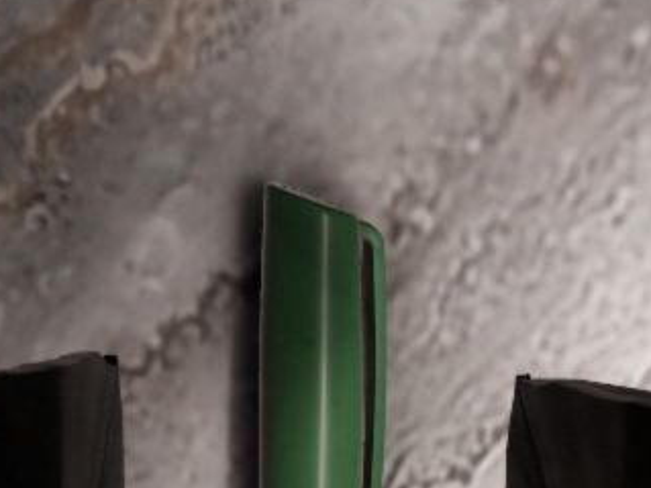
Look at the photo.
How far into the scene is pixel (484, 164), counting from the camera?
12.8 centimetres.
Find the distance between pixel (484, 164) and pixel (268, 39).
3.2 centimetres.
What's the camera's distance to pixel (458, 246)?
13.0 centimetres.
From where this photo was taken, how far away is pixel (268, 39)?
12.3 centimetres.
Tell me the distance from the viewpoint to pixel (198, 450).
13.4 centimetres.
